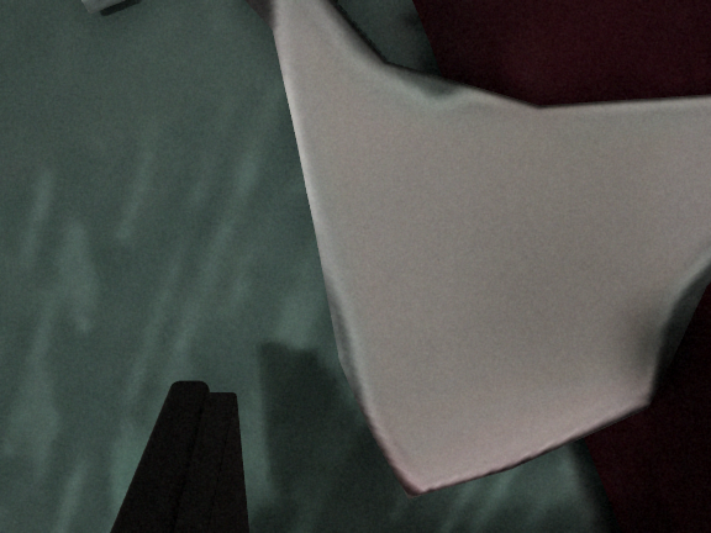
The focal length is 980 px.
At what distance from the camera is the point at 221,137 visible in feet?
0.386

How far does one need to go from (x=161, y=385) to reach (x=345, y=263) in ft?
0.109

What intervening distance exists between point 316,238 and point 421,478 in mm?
42

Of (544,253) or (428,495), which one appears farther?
(428,495)

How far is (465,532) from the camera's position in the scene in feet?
0.491

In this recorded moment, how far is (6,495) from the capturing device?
0.482 ft

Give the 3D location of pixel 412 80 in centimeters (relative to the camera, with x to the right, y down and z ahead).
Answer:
(0.7, -2.1, 11.1)

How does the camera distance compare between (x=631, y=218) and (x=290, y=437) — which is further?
(x=290, y=437)

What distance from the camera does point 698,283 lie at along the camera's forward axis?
124mm

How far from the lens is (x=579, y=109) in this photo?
112 millimetres

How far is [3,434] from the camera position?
141mm

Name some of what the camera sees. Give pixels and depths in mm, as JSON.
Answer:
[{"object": "white curved fabric scrap", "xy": [496, 260], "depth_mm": 123}]

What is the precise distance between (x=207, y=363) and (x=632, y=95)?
0.065 meters

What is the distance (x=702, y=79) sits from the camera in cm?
11.3

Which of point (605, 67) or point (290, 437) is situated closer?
point (605, 67)

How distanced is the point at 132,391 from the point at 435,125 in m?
0.057

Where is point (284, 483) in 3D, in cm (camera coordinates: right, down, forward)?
(-1.0, 3.2, 14.5)

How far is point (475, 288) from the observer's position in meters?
0.125
